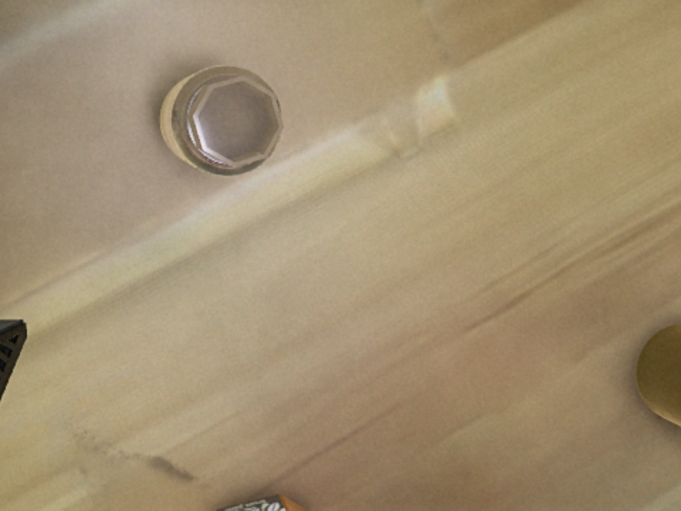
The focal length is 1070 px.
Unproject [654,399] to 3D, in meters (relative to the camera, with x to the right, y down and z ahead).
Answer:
(0.137, 0.063, 0.463)

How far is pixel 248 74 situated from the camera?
0.355 metres

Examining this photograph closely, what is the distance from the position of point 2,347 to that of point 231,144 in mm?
178

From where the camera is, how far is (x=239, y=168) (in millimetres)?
356

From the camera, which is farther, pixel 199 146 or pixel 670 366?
pixel 670 366

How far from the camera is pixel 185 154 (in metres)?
0.355

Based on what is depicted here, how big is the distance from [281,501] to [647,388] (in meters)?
0.167

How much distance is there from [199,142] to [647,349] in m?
0.239

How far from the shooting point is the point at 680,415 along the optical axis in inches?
17.47

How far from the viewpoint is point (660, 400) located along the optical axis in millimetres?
457

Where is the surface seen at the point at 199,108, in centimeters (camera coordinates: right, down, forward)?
(-4.3, -4.5, 32.6)

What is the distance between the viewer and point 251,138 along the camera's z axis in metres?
0.353

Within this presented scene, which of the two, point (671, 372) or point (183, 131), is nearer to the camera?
point (183, 131)

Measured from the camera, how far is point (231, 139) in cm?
35.2

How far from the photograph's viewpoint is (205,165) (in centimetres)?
35.5

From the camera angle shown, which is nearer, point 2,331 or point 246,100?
point 2,331

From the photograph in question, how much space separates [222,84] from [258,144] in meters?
0.032
